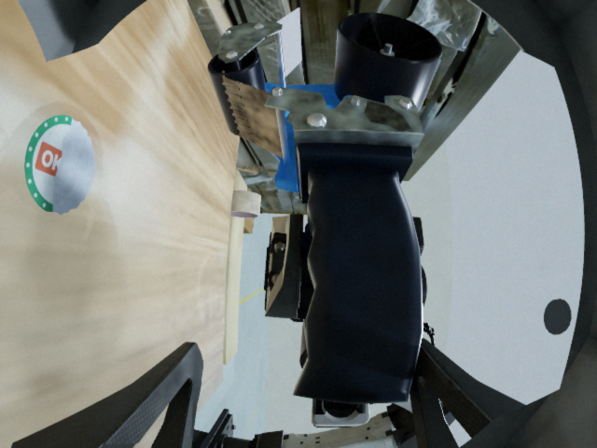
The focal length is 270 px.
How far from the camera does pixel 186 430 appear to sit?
0.231ft

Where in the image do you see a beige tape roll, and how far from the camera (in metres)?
[240, 203], 0.582 metres

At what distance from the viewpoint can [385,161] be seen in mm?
104

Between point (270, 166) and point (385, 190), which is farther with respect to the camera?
point (270, 166)

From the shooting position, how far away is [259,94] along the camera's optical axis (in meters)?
0.117

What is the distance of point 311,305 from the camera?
9.2 centimetres

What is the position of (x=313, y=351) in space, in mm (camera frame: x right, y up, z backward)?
(5, -43, -83)

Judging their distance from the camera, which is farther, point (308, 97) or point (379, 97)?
point (379, 97)

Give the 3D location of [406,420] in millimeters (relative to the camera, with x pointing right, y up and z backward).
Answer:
(170, -311, -319)

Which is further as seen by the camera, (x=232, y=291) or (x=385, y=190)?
(x=232, y=291)

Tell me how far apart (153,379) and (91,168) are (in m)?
0.186

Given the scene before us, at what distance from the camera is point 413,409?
8.0cm

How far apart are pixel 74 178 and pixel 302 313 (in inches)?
7.69

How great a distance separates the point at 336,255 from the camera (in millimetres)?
94

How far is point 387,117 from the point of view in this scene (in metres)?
0.102

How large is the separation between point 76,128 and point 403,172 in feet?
0.727

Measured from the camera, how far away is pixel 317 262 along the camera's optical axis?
0.095 m

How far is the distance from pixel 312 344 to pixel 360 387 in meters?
0.023
